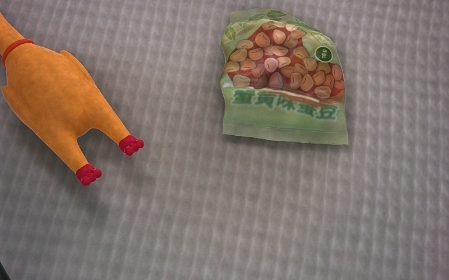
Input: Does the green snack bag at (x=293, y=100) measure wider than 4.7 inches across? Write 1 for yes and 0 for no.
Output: 0
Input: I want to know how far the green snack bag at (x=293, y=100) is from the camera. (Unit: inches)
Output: 16.3 inches.
